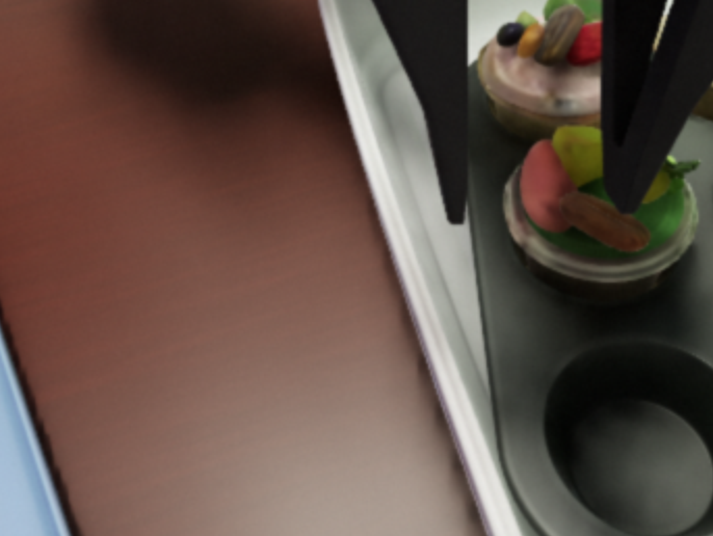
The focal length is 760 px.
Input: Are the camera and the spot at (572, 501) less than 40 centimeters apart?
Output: Yes
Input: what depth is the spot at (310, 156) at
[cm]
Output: 39.3 centimeters
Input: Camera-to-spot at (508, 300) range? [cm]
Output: 28.6 centimeters
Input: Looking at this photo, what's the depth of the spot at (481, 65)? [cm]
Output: 34.2 centimeters
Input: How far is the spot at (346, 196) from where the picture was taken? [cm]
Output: 37.3 centimeters
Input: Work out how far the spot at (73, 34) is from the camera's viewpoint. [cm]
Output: 49.6 centimeters
